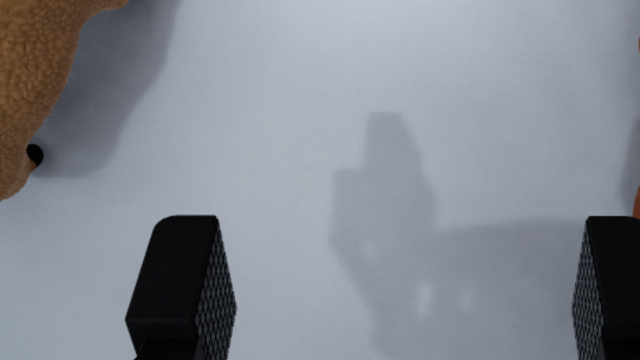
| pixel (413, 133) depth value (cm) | 20 |
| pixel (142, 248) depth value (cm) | 22 |
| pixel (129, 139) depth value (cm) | 21 |
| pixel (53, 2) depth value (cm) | 16 |
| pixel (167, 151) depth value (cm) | 21 |
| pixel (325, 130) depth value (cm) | 20 |
